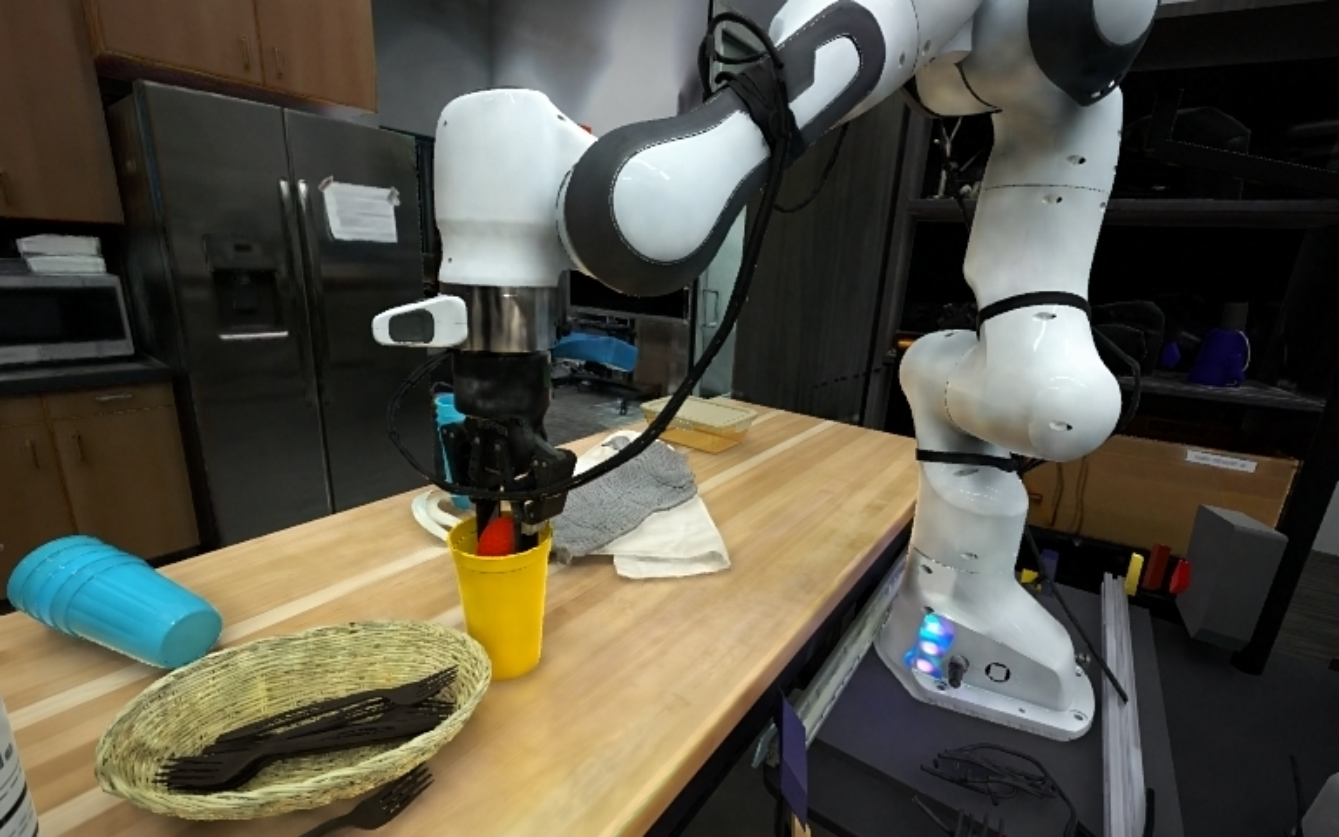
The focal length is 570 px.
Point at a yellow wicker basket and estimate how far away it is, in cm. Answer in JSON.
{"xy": [377, 653], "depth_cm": 47.2}
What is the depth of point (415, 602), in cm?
59.4
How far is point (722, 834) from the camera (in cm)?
137.8
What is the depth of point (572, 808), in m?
0.383
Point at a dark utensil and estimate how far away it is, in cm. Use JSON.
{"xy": [307, 728], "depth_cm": 40.6}
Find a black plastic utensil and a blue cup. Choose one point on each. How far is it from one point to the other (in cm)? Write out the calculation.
Black plastic utensil: pixel (368, 815), depth ~ 37.1 cm
Blue cup: pixel (164, 625), depth ~ 47.0 cm
Gap across the image ~ 23.7 cm
Depth gap = 47.0 - 37.1 = 9.9 cm
Distance = sqrt(gap across the image**2 + depth gap**2) = sqrt(23.7**2 + 9.9**2) = 25.7 cm
